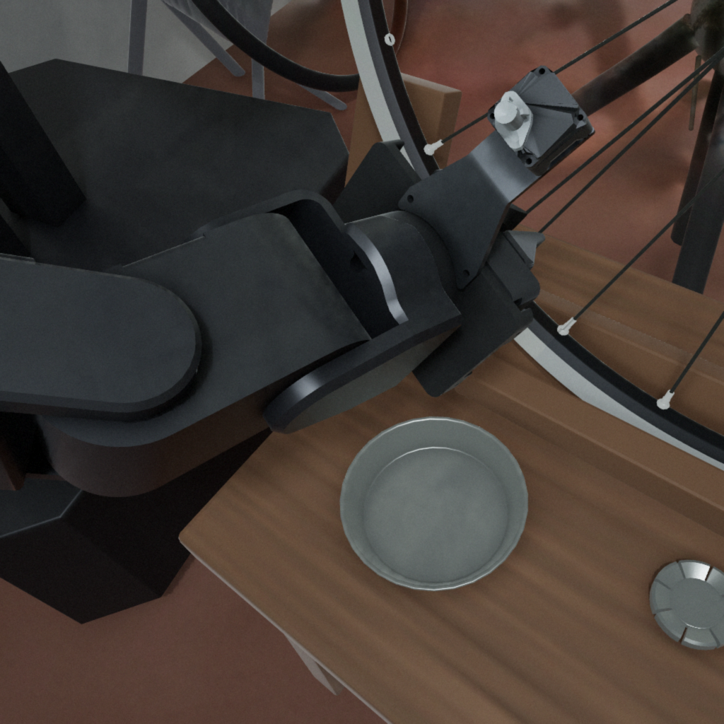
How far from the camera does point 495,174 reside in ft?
0.855

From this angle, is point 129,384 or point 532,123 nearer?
point 129,384

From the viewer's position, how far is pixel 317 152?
79.2cm

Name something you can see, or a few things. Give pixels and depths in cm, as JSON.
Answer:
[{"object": "round grey container", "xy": [404, 516], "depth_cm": 38.3}, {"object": "thin dark tyre", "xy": [240, 35], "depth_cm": 105.4}, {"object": "round light grey disc", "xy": [674, 596], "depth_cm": 33.6}]

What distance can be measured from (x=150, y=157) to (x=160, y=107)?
0.103m

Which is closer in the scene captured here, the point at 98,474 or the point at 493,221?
the point at 98,474

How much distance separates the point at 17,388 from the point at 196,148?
0.713 meters

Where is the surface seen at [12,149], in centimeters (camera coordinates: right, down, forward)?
(-35.9, -21.8, 71.1)

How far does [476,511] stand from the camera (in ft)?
1.239

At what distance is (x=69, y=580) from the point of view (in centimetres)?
64.9

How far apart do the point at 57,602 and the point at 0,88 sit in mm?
506

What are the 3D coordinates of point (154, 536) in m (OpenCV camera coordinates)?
(-0.206, 0.173, 0.687)

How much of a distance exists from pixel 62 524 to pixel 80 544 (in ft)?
0.133

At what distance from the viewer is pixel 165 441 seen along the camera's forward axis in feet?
0.665

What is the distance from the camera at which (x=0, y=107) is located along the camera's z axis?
686mm

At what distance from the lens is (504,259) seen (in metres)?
0.294

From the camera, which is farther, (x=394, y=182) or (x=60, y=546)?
(x=60, y=546)

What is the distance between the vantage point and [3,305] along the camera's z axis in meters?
0.189
